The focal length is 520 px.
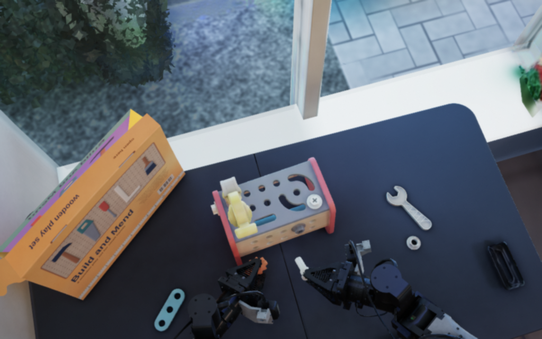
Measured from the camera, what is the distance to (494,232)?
1.285 metres

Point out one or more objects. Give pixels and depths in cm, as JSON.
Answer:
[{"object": "grey toy wrench", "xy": [398, 202], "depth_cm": 131.1}, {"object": "teal toy link strip", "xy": [173, 301], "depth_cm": 123.1}, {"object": "orange cardboard toy box", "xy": [94, 208], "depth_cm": 105.2}, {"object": "black case", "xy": [504, 266], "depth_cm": 125.0}]

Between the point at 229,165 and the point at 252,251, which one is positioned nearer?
the point at 252,251

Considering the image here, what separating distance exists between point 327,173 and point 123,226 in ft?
1.707

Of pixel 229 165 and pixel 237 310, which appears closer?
pixel 237 310

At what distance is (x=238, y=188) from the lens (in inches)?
42.51

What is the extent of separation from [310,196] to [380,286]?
0.905ft

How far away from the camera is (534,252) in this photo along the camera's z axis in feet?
4.148

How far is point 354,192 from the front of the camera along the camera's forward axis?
1.329 meters

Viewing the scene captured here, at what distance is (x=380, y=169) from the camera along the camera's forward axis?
135.1 cm

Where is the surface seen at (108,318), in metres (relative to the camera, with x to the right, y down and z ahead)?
(-0.380, 0.348, 1.227)

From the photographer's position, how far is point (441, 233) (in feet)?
4.218

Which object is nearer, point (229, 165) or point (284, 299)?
point (284, 299)

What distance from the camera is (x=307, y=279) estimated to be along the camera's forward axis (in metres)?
1.130

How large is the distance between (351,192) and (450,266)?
0.293 meters

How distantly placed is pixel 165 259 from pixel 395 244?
560mm

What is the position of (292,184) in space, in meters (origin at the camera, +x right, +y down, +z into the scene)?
(0.048, 0.033, 1.176)

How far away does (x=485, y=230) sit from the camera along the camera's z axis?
1.287m
